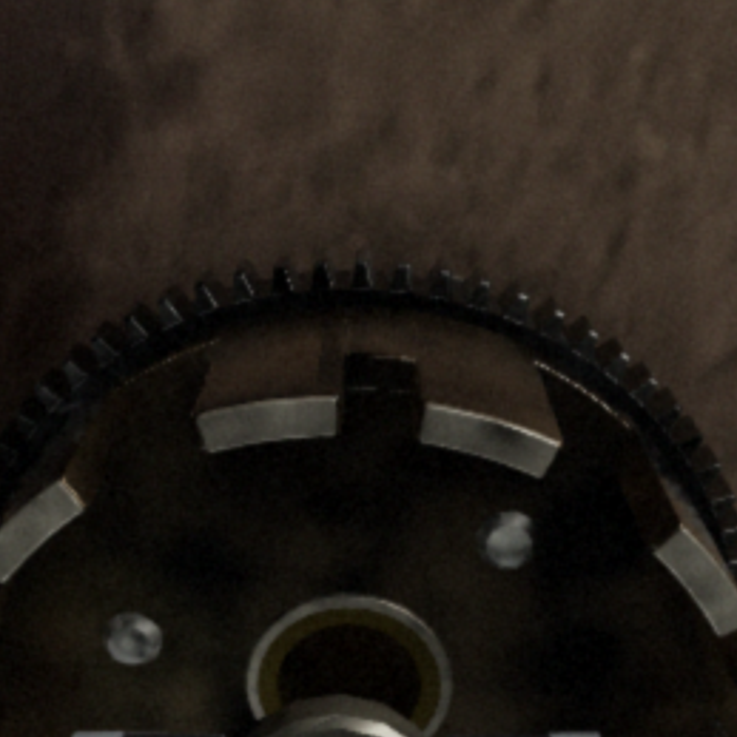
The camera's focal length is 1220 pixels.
Question: If you measured straight from the surface at (559,644) to the surface at (399,453) with a ruler, what would you get? Answer in centimeters.
Answer: 3.6 centimetres

Question: The surface at (322,675) closer than 44 centimetres to the lens?
Answer: yes

Question: how far apart the surface at (470,283) and the surface at (322,675)
Answer in centimeters.
Answer: 6.7 centimetres

Question: How far away does the surface at (399,453) sit from the point where this was shot? Answer in centimeters.
Answer: 15.8 centimetres

Question: Work out how far the surface at (470,283) is from the camera's viewpoint. Answer in centimeters.
Answer: 16.1 centimetres

